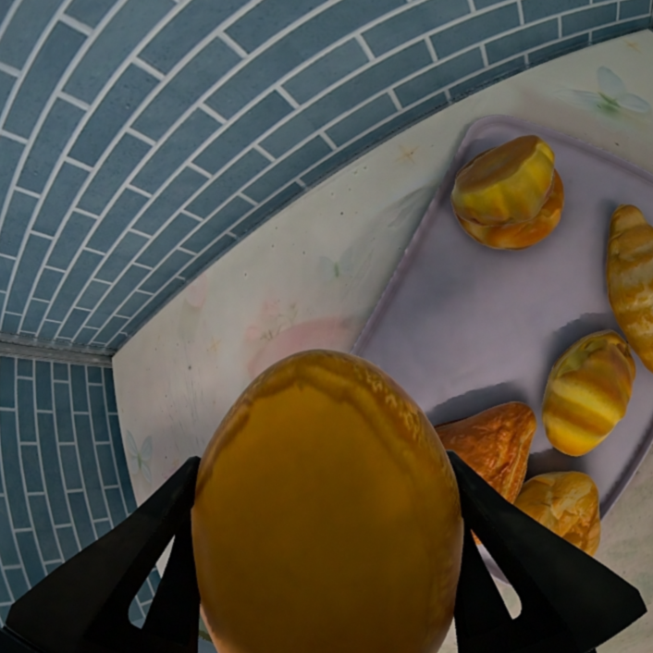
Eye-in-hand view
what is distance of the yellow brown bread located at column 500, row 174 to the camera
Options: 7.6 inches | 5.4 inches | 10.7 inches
7.6 inches

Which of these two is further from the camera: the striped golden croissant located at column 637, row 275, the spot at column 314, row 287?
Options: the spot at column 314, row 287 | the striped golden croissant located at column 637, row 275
the spot at column 314, row 287

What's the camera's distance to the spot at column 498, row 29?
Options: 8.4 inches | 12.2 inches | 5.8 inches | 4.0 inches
8.4 inches

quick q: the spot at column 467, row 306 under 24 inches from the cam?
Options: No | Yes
Yes

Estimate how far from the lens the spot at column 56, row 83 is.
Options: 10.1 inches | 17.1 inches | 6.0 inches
6.0 inches

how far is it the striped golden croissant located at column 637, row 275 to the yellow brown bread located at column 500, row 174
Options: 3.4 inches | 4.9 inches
4.9 inches

